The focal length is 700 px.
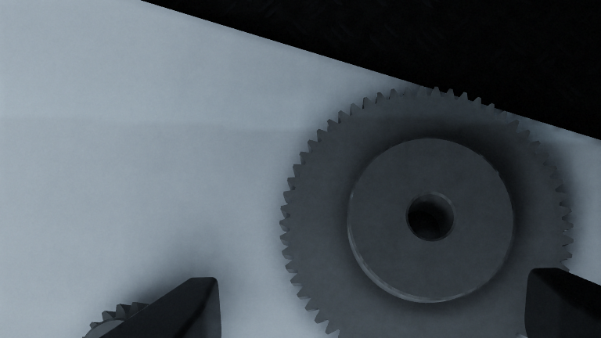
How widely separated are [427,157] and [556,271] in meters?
0.046

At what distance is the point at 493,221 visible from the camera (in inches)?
5.50

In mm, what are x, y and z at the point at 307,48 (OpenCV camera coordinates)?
(2, -31, 179)

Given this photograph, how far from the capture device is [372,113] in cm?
15.7

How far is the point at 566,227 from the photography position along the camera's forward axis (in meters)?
0.149

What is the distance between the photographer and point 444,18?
17.9 centimetres

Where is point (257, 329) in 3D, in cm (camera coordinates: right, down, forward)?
(-1.0, 3.6, 15.7)

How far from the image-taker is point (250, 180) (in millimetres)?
165

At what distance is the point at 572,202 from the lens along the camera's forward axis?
160mm

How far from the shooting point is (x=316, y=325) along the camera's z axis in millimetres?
156

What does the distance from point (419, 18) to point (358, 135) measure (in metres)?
0.043

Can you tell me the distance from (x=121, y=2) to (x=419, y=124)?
3.19 inches

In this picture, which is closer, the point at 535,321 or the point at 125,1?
the point at 535,321

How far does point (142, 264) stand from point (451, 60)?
0.090 m

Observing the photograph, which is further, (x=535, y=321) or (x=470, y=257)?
(x=470, y=257)

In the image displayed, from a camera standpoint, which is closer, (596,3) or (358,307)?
(358,307)

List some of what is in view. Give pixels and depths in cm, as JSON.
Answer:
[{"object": "grey round disc", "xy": [366, 232], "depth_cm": 14.1}]

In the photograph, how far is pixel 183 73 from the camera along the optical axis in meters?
0.172
